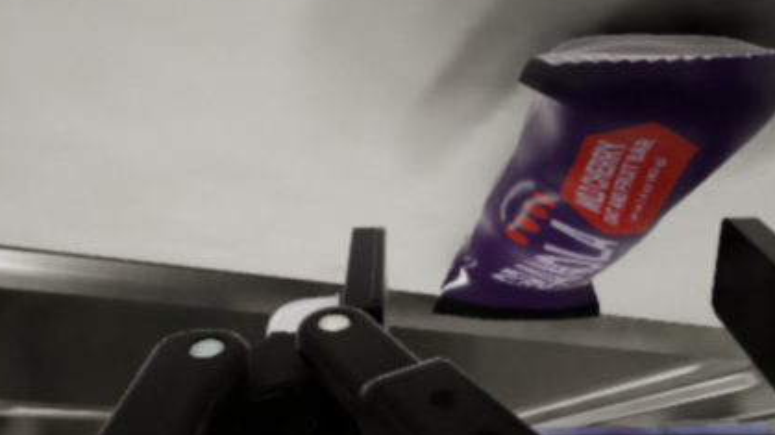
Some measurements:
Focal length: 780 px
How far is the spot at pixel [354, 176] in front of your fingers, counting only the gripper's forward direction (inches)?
About 1.1 inches along the axis.
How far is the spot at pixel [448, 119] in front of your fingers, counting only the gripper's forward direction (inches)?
About 0.3 inches along the axis.
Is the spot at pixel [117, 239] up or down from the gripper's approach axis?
You'd move down.
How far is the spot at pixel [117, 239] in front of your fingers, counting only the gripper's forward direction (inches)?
About 2.4 inches along the axis.
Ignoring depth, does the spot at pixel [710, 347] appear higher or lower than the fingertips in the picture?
In the picture, the spot at pixel [710, 347] appears lower than the fingertips.
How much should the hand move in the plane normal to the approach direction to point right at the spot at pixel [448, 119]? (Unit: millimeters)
The gripper should go 21 millimeters left and 27 millimeters up.
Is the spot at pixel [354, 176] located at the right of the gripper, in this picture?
No
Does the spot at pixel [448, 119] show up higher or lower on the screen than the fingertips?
In the picture, the spot at pixel [448, 119] appears higher than the fingertips.
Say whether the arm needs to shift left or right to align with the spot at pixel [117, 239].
The spot at pixel [117, 239]? left.
